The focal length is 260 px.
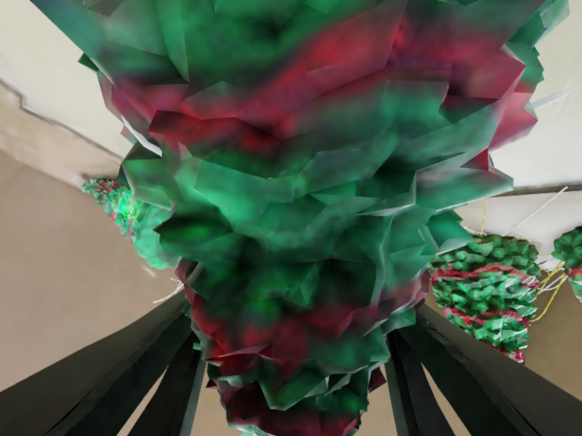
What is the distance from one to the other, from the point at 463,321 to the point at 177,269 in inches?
11.08

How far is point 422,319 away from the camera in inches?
2.71

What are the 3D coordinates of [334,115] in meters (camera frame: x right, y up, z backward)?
(0.005, 0.012, -0.031)

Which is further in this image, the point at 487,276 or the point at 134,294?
the point at 134,294

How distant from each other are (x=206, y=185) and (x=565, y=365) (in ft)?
1.270

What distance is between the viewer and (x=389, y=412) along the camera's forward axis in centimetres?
30.0

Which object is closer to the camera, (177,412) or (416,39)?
(416,39)

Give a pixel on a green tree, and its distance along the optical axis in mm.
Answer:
[576,258], 216 mm

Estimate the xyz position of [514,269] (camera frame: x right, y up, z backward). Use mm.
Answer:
(202, -47, -238)

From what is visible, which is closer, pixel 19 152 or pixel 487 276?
pixel 487 276

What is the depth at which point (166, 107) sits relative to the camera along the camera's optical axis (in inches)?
1.42

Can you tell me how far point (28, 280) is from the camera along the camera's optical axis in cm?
35.7

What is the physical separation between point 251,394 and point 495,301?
0.271 meters

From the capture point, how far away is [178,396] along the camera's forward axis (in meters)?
0.076

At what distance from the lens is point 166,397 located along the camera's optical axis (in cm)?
7.6

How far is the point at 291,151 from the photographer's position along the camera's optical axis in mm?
33

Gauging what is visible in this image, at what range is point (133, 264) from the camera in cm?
44.2

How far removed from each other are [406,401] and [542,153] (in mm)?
188
